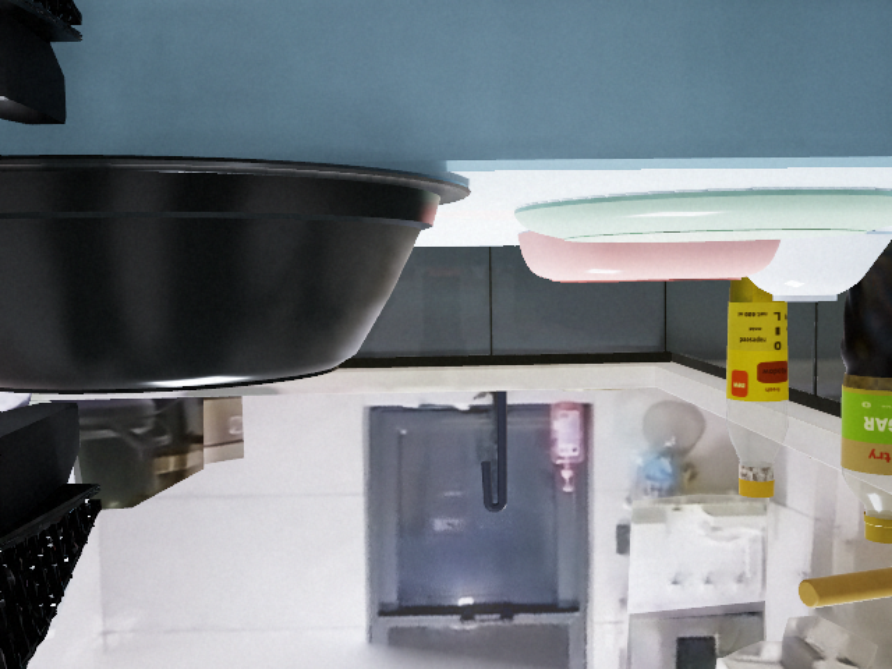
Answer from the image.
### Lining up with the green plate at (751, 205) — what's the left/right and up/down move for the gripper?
right 15.6 centimetres; up 1.6 centimetres

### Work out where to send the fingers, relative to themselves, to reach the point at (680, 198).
right 13.6 centimetres; up 1.9 centimetres; forward 9.3 centimetres

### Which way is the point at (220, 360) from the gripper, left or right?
right

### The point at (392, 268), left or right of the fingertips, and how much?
right 6.0 centimetres

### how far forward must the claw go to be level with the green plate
approx. 9.2 centimetres

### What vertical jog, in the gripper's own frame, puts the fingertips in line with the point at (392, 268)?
down 0.1 centimetres

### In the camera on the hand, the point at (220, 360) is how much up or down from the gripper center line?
down 2.0 centimetres

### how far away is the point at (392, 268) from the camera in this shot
approx. 22.8 centimetres

